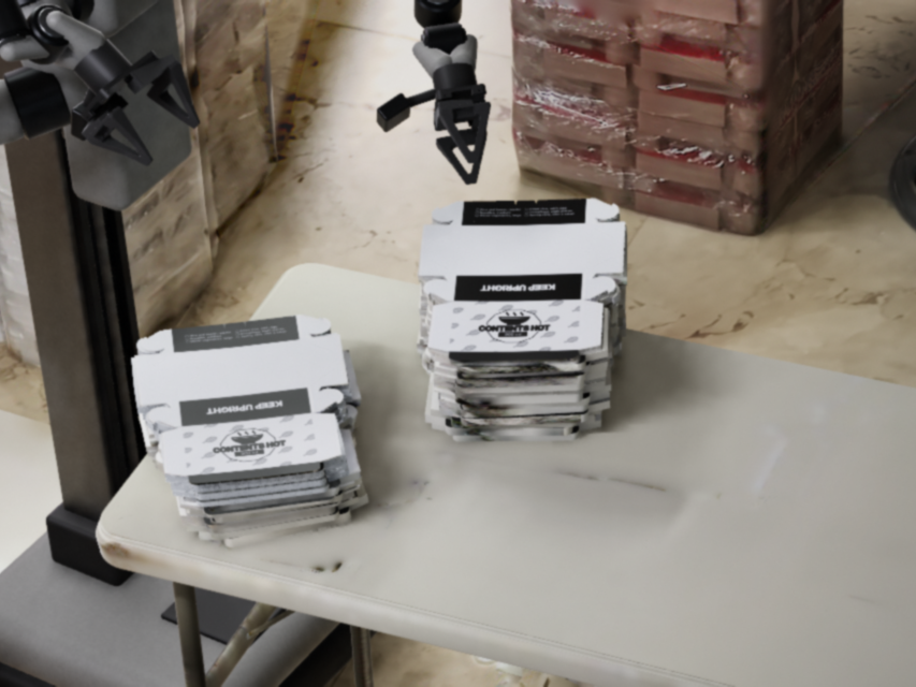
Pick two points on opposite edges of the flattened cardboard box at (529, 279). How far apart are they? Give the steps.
Actual size: about 23.5 cm
Endpoints: (426, 282), (610, 278)
Apparent size = sqrt((610 - 426)^2 + (282 - 278)^2) = 184 px
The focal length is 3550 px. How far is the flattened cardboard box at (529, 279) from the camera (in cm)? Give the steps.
Depth = focal length * actual size / apparent size = 3550 * 23.5 / 184 = 453.4 cm
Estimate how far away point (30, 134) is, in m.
4.420
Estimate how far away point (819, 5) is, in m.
6.042
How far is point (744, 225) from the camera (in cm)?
607.1
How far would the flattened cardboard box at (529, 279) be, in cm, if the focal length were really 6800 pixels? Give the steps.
Depth = focal length * actual size / apparent size = 6800 * 23.5 / 184 = 868.5 cm
